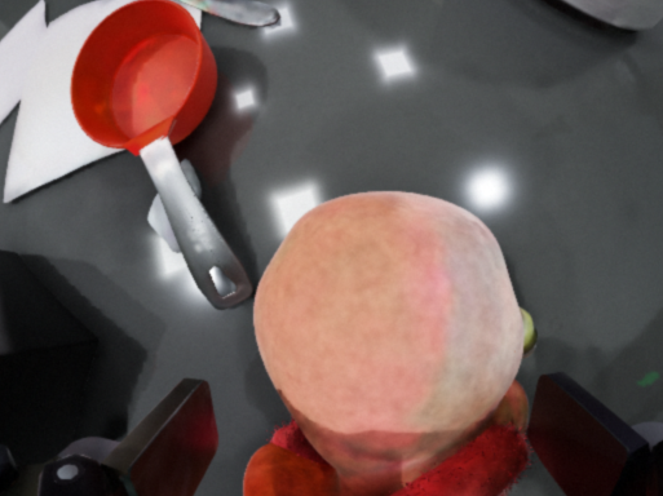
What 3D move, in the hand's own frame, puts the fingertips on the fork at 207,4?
Left 3.7 inches, then up 6.9 inches, then forward 3.5 inches

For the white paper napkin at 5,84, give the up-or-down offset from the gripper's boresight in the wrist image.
Up 6.6 inches

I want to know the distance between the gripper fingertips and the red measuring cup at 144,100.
6.7 inches

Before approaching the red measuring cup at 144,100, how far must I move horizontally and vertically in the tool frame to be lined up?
Left 4.5 inches, then up 4.3 inches

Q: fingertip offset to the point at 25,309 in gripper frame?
Left 6.4 inches, then up 0.3 inches, then forward 0.9 inches

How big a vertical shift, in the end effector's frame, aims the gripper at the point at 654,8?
Up 7.2 inches

